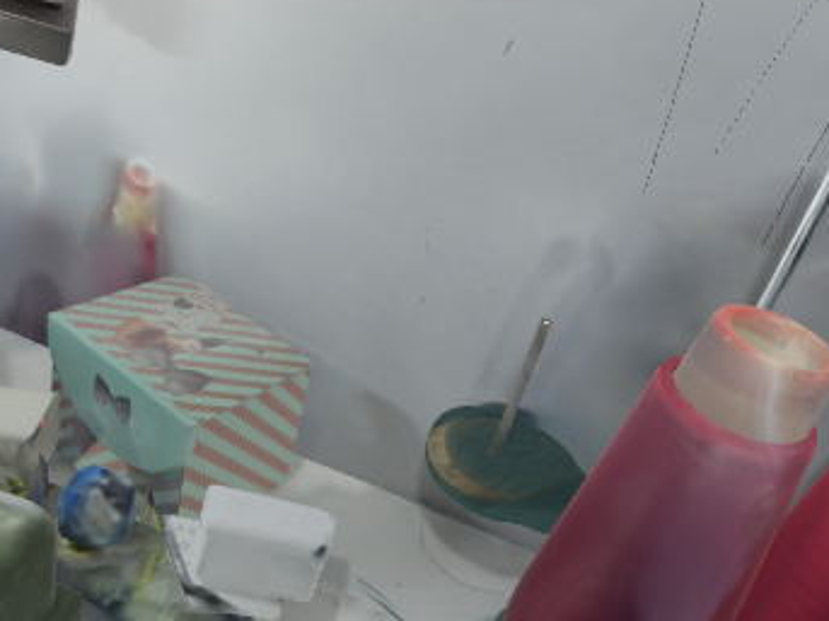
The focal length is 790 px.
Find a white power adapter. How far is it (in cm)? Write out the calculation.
Location: (279, 540)
Edge pixels: (226, 613), (252, 493)
Apparent span = √((252 − 226)² + (613 − 493)²) = 123 px
Real span ≈ 6.3 cm
Distance from the camera = focal length × real span / apparent span = 790 × 6.3 / 123 = 40.5 cm
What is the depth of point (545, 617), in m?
0.305
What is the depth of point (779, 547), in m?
0.346
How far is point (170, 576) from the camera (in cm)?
40.8
